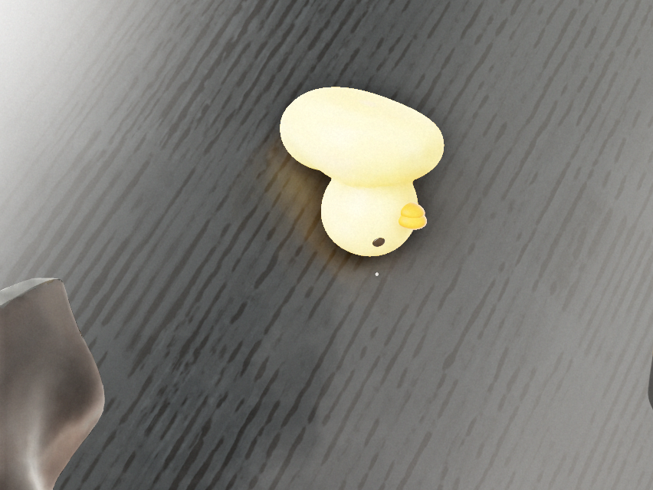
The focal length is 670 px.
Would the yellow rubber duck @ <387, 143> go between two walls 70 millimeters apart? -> Yes.
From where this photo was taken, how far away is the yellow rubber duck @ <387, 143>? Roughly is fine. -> About 0.17 meters.
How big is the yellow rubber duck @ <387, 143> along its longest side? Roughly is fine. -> About 0.05 meters.
